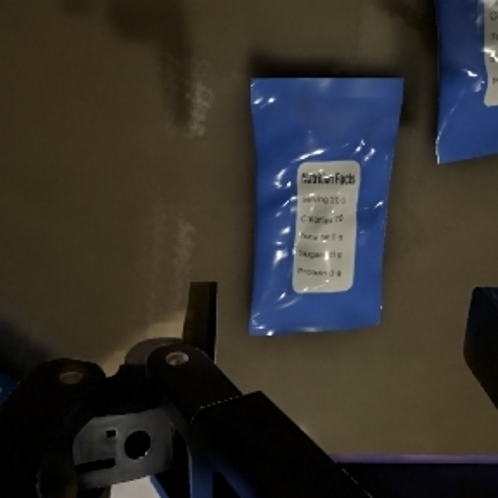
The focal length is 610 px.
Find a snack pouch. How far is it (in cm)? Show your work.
Position in the image: (317, 123)
Opposite edges: (325, 329), (327, 77)
Apparent size = √((327 - 325)² + (329 - 77)²) = 252 px
Real size ≈ 8.9 cm
Distance from the camera = focal length × real size / apparent size = 610 × 8.9 / 252 = 21.5 cm
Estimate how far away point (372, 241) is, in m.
0.215
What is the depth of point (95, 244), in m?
0.217
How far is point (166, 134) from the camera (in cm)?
20.6
